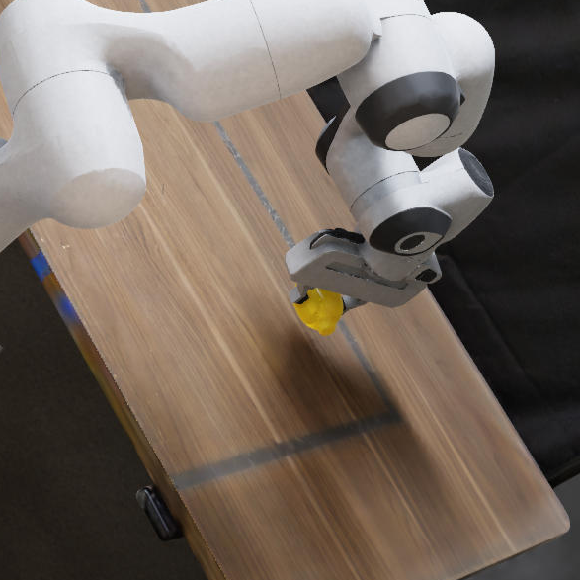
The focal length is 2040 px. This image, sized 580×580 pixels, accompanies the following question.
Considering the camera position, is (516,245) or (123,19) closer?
(123,19)

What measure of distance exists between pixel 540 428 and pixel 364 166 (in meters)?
0.685

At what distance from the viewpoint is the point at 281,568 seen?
235.1cm

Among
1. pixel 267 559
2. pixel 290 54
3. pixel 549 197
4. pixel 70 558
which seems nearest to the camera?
pixel 290 54

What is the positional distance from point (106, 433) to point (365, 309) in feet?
3.295

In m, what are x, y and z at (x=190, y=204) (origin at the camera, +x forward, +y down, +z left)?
(2.653, -0.111, 0.129)

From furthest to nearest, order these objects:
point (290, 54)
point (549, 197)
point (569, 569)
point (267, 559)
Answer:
point (569, 569), point (549, 197), point (267, 559), point (290, 54)

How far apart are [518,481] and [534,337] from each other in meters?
0.214

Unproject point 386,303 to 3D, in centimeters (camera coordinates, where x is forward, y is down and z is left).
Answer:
(260.6, 1.8, -12.3)

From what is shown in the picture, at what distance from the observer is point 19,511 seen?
341.1 centimetres

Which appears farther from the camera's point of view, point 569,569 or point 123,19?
point 569,569

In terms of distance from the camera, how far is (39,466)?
11.501 ft

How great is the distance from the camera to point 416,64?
1983mm

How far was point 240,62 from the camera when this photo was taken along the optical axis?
75.22 inches

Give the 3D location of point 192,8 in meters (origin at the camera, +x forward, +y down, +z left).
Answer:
(1.938, -0.267, 0.093)

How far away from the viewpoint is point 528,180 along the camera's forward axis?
2.866 meters

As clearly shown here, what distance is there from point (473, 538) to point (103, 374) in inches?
23.43

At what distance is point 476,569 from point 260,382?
380mm

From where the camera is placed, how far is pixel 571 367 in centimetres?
287.3

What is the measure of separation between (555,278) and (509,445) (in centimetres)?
24.3

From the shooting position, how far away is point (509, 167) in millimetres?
2878

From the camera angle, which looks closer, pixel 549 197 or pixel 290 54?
pixel 290 54

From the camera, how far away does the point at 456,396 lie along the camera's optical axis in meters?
2.835
